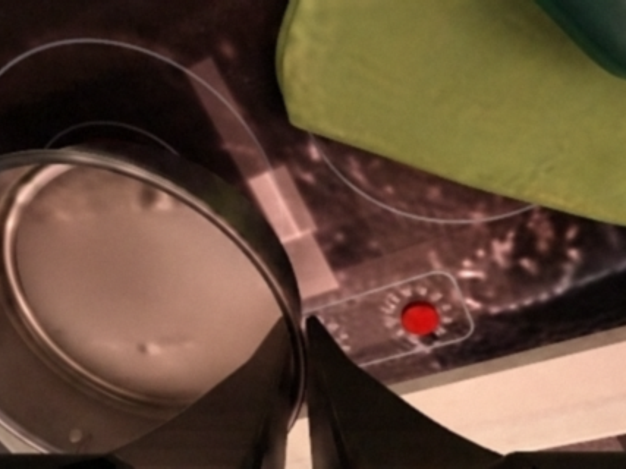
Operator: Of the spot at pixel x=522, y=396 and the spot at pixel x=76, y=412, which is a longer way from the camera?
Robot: My answer is the spot at pixel x=522, y=396.
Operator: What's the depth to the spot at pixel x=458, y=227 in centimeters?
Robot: About 14.8 centimetres from the camera.
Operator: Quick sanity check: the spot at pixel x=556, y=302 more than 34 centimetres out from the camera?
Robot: no
